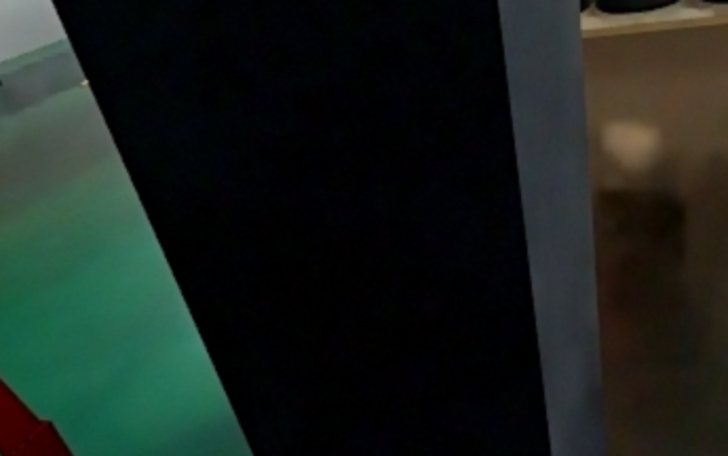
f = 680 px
<question>Which sits closer to the camera, the surface at (190, 203) or the surface at (615, 32), in this frame?</question>
<answer>The surface at (190, 203)</answer>
<question>what is distance between the surface at (349, 425) and the surface at (680, 89)
Spell it out.</question>
<answer>Two hundred forty-six millimetres</answer>
<question>Where along the depth axis is the surface at (233, 381), counting from the camera? Spell it out.</question>
<answer>Two hundred ninety-one millimetres</answer>
<question>Let me know the depth of the surface at (349, 425). Spell it out.</question>
<answer>Two hundred seventy-seven millimetres</answer>
<question>Find the difference in distance from the camera, the surface at (680, 89) versus the surface at (304, 269). Spell it out.</question>
<answer>One hundred fourteen millimetres</answer>
<question>Quick one: depth of the surface at (648, 226)? Spell it out.</question>
<answer>Four hundred one millimetres</answer>
<question>Taking depth into account, what's the distance between the surface at (648, 226) and the surface at (190, 203)? Spell it out.</question>
<answer>Two hundred seventy-seven millimetres</answer>
